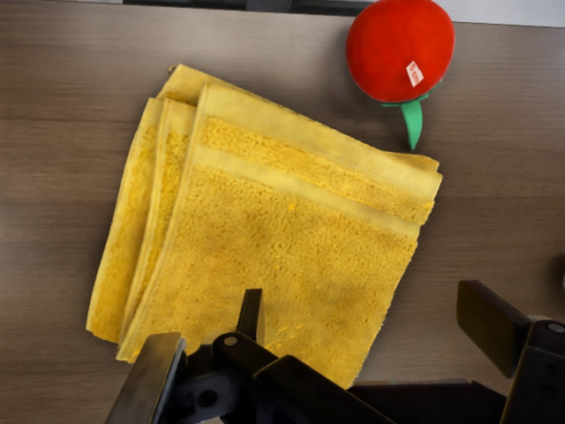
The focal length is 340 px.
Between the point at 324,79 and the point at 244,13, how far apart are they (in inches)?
2.24

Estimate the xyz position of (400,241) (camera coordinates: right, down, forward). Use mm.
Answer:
(72, 18, 211)

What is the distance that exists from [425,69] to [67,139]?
0.193 metres

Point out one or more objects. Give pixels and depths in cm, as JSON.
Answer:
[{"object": "red plush toy", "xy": [394, 39], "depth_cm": 15.8}]

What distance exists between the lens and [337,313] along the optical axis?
0.719 feet

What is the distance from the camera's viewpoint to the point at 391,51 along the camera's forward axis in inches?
6.29

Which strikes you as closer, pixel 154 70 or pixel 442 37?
pixel 442 37

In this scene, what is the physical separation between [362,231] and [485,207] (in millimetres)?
96

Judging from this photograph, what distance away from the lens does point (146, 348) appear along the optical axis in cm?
9.7

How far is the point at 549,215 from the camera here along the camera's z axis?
24.4cm

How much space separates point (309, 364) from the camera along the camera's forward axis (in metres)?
0.220

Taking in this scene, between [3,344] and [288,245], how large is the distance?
19.1 centimetres

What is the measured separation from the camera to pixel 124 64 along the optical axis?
189 mm

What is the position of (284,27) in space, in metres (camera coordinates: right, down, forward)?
(0.001, -0.104, 0.195)

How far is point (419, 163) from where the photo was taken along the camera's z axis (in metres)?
0.209

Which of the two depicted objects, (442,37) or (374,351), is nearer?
(442,37)

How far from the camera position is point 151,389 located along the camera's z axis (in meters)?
0.082

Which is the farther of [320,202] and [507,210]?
[507,210]
